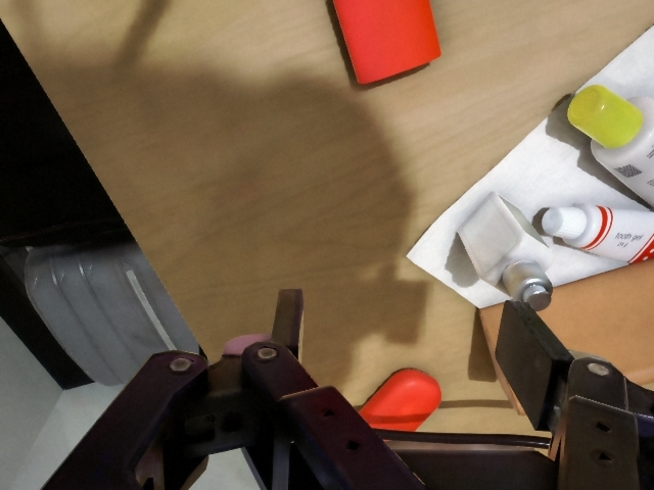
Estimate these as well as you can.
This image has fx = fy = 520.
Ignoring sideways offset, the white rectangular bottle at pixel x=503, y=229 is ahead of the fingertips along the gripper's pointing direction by 9.4 cm.
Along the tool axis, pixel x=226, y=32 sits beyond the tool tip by 11.2 cm.
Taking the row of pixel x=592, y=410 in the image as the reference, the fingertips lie above it.
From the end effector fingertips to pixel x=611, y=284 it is 20.1 cm.
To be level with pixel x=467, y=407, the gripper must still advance 16.6 cm.
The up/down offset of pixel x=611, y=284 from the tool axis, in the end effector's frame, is 4.6 cm down.
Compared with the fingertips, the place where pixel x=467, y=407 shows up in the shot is lower.
